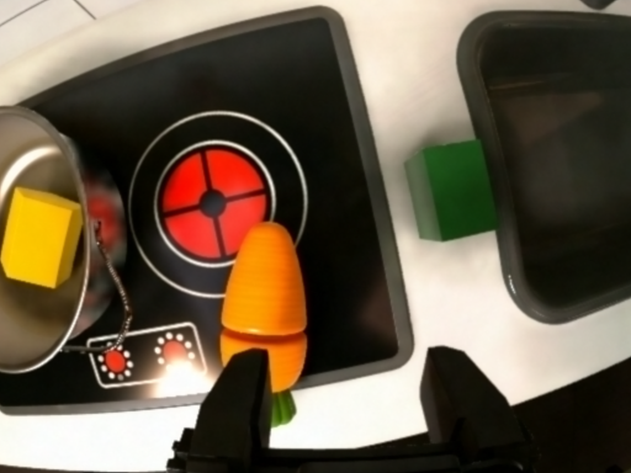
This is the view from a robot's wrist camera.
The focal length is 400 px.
Out of the yellow block at (32, 248) and pixel (624, 418), the one further from the camera is pixel (624, 418).
The distance from the camera to pixel (507, 131) minus the distance to the green block at (466, 210) comes out to 0.096 meters.
The distance between the camera and the carrot at (261, 293) comes out to 0.152 meters.
The estimated depth of pixel (171, 266) from the camera is 0.187 meters.
Pixel (160, 456) has a depth from the camera of 0.195 meters.
In this image, the depth of pixel (86, 335) is roughly 0.188 meters.
The z-distance from the camera to pixel (334, 106) is 0.184 meters.
Pixel (377, 431) has a depth from the camera of 0.193 meters.
